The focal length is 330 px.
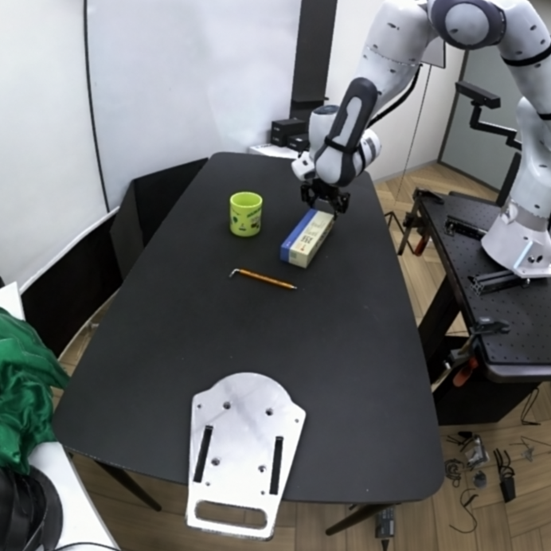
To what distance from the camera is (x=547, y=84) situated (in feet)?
1.182

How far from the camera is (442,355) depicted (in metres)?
1.139

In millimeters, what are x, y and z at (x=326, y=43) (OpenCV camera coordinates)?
(318, -1466, 1706)

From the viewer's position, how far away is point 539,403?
51.69 inches

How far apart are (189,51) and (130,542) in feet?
6.617

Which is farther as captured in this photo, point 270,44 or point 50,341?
point 270,44

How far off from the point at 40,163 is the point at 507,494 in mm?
2426

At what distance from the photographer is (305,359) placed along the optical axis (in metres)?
0.616

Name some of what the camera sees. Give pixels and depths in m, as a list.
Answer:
- black box [295, 128]: 1.789 m
- silver metal mounting plate [256, 416]: 0.498 m
- yellow green mug [240, 212]: 0.853 m

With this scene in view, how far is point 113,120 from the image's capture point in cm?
120.6

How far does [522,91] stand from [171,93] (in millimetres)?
1394

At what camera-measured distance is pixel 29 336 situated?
0.575m

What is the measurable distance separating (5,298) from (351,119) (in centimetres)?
93.4

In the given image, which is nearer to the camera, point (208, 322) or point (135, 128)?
point (208, 322)

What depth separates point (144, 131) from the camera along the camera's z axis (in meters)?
1.341

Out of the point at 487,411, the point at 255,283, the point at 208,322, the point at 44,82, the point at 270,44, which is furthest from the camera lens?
the point at 270,44

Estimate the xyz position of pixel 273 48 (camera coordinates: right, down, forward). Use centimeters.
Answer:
(-1.7, -124.4, 150.8)

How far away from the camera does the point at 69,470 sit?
1.352 feet
